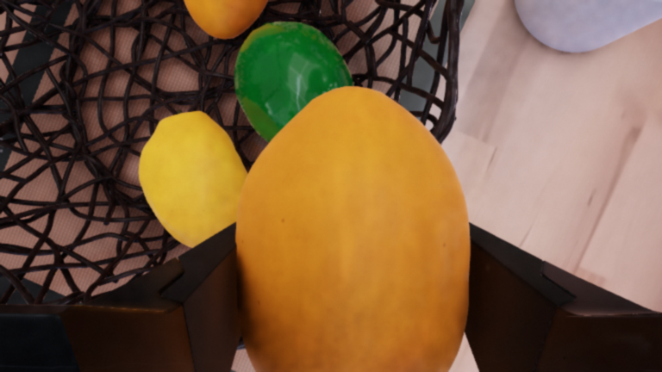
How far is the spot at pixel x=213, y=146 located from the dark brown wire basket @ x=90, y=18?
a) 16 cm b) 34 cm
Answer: a
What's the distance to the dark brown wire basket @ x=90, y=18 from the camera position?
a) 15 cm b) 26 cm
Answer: b
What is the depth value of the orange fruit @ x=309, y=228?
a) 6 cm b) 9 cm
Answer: a
